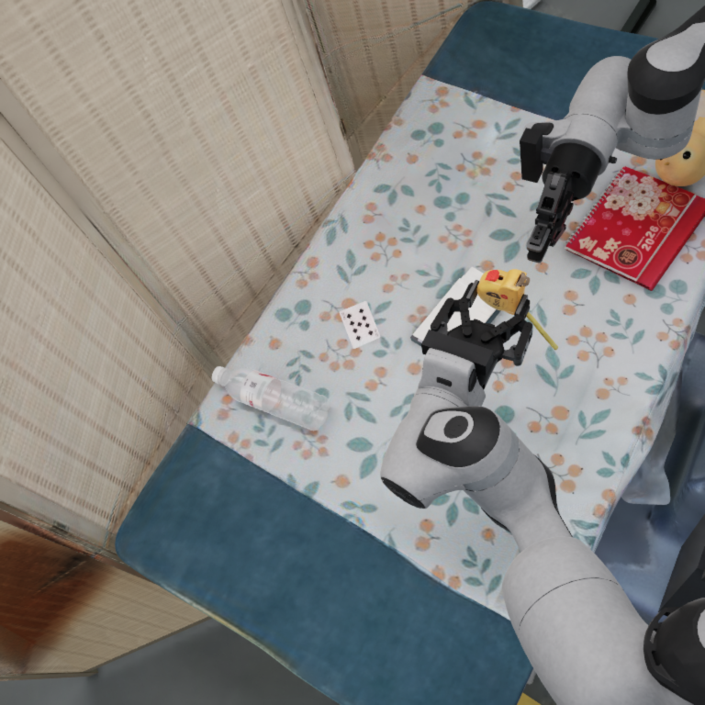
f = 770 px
How far off is the yellow tape measure at (506, 295) from whoever took this picture?
~3.6 ft

Does the camera see the spot at pixel (294, 138) from a shorter distance than the spot at pixel (401, 639)?
no

Camera-to-clear plastic water bottle at (282, 399) range?
~4.4 ft

Is the red desk calendar at (645, 221) more distant from the camera than 7 ft?
no

need distance the red desk calendar at (645, 221) to the yellow tape measure at (506, 295)
~1.5 ft

From the camera's point of view, is the spot at pixel (146, 613) more than 8 ft away?
no

what depth is the spot at pixel (582, 374) at
~4.3 ft

